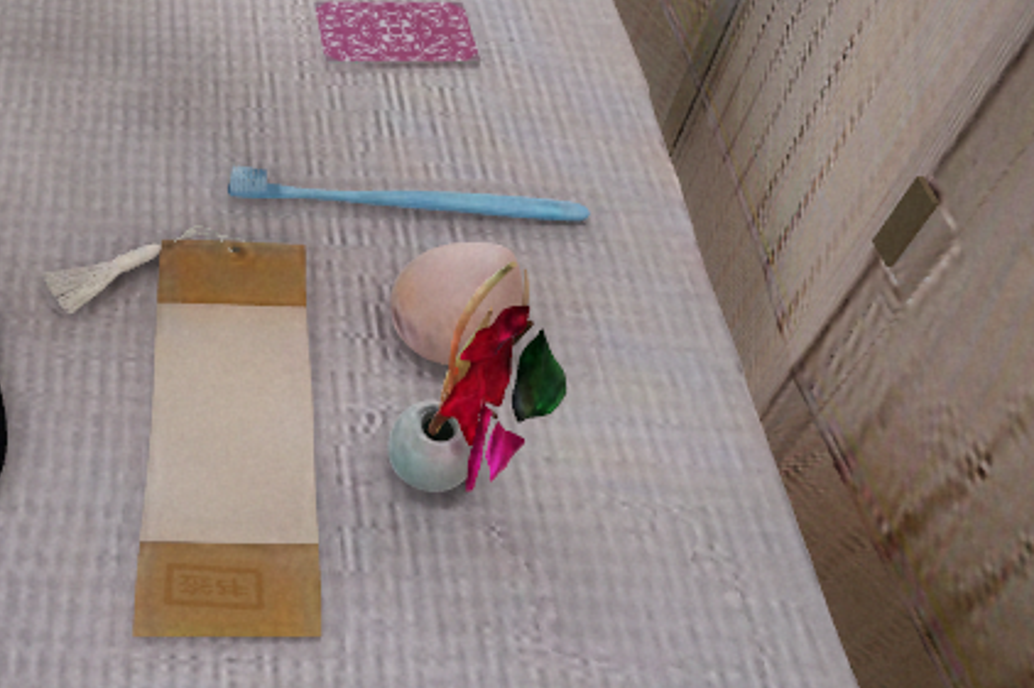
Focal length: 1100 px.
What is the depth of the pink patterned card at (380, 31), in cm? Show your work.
Actual size ≈ 9.4 cm
Edges: (318, 31), (469, 31)
Size in pixels = 469 − 318 = 151 px
Distance from the camera = focal length × actual size ÷ size in pixels = 1100 × 9.4 ÷ 151 = 68.5 cm
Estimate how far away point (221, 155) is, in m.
0.593
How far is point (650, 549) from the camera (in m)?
0.481
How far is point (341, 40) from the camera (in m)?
0.656
